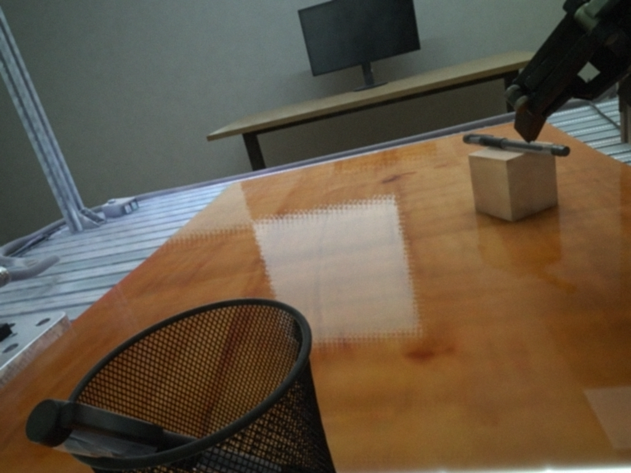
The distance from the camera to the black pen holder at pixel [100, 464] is 5 inches.
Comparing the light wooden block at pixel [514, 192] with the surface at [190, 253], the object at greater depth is the surface at [190, 253].
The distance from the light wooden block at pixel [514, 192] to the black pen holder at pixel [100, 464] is 17 inches.
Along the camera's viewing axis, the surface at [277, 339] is 8 inches out.
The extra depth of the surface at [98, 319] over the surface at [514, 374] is 9 inches.
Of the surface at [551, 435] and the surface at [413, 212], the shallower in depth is the surface at [551, 435].
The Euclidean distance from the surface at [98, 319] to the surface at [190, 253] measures 6 inches.
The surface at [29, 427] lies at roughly 5 inches from the camera.
